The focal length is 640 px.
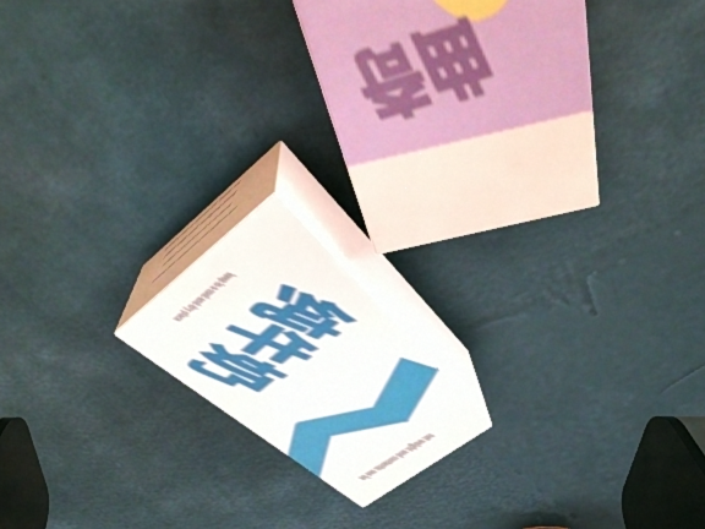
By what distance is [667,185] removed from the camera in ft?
0.687

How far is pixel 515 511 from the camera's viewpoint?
290 millimetres

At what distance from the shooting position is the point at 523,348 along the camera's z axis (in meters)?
0.241

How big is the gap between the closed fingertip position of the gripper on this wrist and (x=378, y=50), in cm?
8.7

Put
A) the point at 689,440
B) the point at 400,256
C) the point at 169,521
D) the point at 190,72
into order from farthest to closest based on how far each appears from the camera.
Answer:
1. the point at 169,521
2. the point at 400,256
3. the point at 190,72
4. the point at 689,440

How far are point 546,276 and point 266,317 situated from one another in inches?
4.00

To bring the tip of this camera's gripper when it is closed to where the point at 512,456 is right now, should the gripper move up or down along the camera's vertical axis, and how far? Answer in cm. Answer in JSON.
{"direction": "down", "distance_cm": 5.5}

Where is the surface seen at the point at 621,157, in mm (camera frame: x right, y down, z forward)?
(83, -33, 203)

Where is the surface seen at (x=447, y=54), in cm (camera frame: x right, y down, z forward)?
(2.1, -4.7, 14.6)

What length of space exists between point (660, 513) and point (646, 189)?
14.4 centimetres

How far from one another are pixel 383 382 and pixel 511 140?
8.1 cm

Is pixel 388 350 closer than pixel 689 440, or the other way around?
pixel 689 440

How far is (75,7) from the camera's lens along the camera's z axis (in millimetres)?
171

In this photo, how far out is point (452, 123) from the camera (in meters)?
0.154

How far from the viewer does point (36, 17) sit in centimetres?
17.1

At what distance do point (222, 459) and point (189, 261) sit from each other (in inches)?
4.80

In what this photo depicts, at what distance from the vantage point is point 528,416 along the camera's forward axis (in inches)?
10.23

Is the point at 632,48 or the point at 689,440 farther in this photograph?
the point at 632,48

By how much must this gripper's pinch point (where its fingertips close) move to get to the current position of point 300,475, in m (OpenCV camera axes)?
(-0.020, 0.065, 0.175)

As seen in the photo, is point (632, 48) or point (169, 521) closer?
point (632, 48)

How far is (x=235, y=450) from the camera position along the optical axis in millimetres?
262

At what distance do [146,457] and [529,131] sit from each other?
20.0cm

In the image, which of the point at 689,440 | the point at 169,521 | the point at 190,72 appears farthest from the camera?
the point at 169,521

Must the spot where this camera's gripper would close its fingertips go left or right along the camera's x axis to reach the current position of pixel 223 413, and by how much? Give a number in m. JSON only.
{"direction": "left", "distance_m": 0.048}

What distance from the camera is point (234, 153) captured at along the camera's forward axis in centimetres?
19.5

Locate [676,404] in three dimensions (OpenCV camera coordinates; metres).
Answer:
(0.127, 0.055, 0.260)

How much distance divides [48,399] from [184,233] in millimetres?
99
